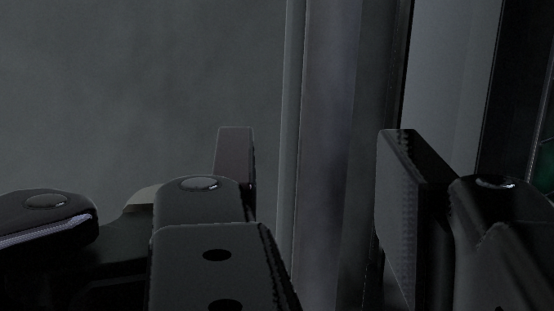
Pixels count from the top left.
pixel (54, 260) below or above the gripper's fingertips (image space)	below
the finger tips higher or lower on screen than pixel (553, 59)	lower
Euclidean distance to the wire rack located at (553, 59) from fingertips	161 millimeters
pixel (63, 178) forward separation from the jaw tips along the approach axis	113 millimeters
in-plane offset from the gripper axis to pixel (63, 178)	82 millimeters to the left and 36 millimeters down
